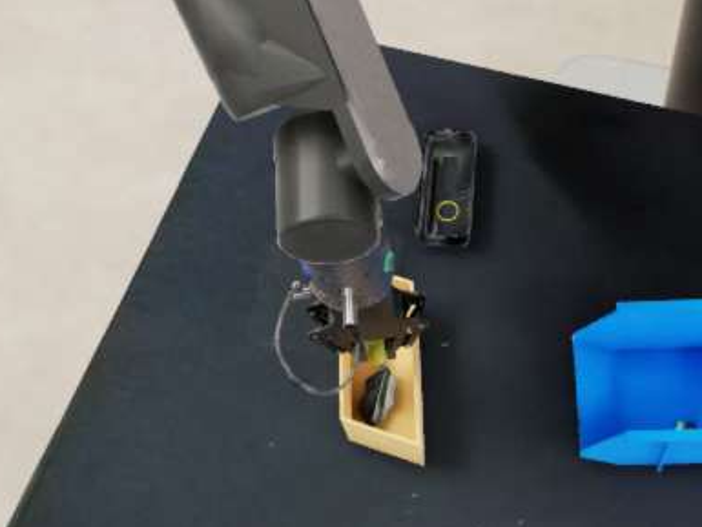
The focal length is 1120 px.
> Estimate the distance that separates point column 671, row 378 and the black open container at column 449, row 154. Use cm.
28.7
> Give an estimate of the distance between the blue parts bin at column 666, row 349 and point column 252, row 219. Use cm.
38.4
> Report the depth value at the blue parts bin at column 666, row 349. Use cm.
91.3
> Point column 179, row 166 — depth, in cm?
195.7
> How far is the black open container at column 449, row 154 from me, looking through this camera, in cm?
102.7
> If I'm looking through this camera, how far away is point column 354, row 407, in cm?
92.7
> Quick one: depth of point column 10, row 206, in cm?
196.7
> Which is nearer in depth, point column 13, row 274 or point column 671, row 378?
point column 671, row 378
